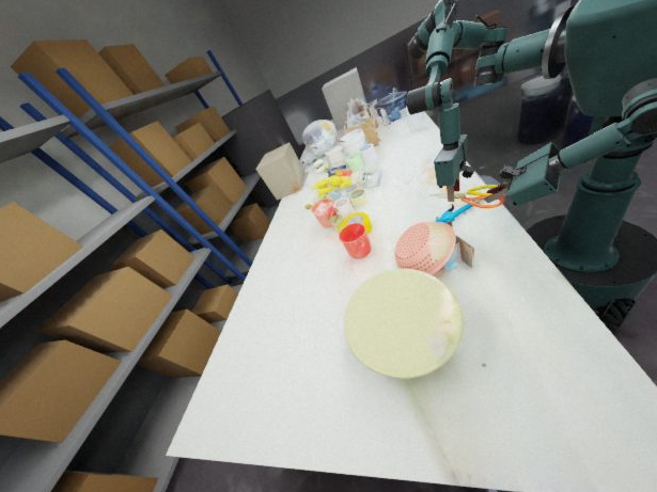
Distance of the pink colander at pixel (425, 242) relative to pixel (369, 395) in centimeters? Approximately 45.7 cm.
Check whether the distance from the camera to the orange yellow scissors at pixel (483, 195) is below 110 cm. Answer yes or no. Yes.
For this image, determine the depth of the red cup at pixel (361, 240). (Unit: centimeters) Approximately 88.0 cm.
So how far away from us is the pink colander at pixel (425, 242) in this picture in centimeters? Approximately 68.3 cm.
